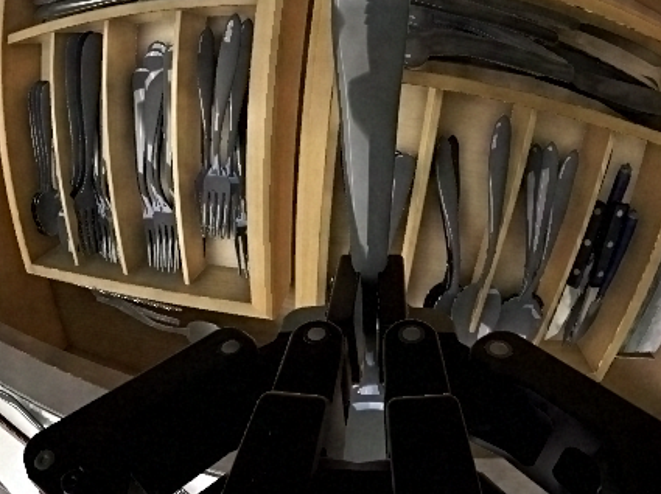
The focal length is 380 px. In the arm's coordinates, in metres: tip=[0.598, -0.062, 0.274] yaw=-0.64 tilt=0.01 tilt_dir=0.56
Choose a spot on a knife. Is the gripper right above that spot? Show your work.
Knife: at (607, 250)
Spot straight below the gripper: (378, 162)
Offset right in the image ≈ 0.203 m
Offset up in the image ≈ -0.070 m
Image right, in the arm's axes = (cos(yaw), sin(yaw)) = (cos(-0.64), sin(-0.64)) = (0.802, -0.597)
Image up, in the arm's axes = (-sin(yaw), cos(yaw)) = (0.597, 0.802)
Move = offset right × image right + offset up × image up = 0.203 × (0.802, -0.597) + (-0.070) × (0.597, 0.802) = (0.121, -0.177) m
New position = tip + move = (0.598, -0.062) + (0.121, -0.177) = (0.719, -0.239) m
Length of the move = √(0.121² + (-0.177)²) = 0.214 m
Lined up (within 0.02 m)? 0.214 ≥ 0.02, so no
